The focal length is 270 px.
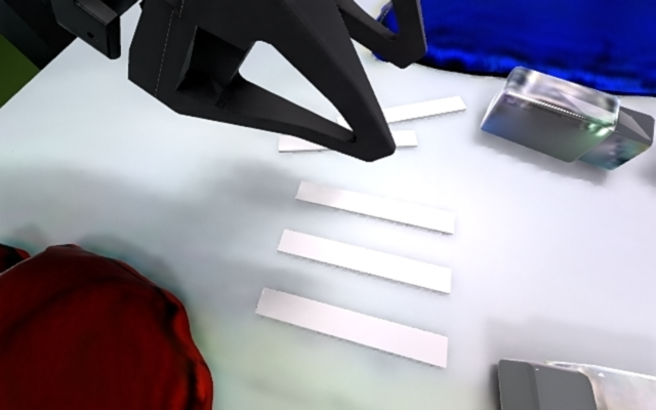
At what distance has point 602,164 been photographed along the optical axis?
0.641 ft

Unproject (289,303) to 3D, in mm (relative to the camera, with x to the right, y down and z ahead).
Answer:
(-23, 60, 162)

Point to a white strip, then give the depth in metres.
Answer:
(275, 300), 0.163 metres

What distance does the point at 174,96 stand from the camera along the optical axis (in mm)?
83

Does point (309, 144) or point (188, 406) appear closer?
point (188, 406)

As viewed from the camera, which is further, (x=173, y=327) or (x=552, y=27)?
(x=552, y=27)

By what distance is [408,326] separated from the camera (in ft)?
0.508

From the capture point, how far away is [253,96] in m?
0.094

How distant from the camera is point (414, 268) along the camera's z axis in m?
0.170

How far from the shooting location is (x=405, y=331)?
0.153m

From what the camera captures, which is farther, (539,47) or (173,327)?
(539,47)

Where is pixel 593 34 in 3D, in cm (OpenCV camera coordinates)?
(22.5, -14.5, 22.6)

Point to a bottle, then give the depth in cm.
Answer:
(533, 118), 19.2 cm

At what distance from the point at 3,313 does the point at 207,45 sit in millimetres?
143

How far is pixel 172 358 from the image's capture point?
0.131 metres

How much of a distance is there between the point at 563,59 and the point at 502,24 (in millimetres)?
62

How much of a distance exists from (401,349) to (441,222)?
0.084 m

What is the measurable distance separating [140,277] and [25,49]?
566 millimetres

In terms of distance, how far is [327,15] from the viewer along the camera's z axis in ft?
0.200
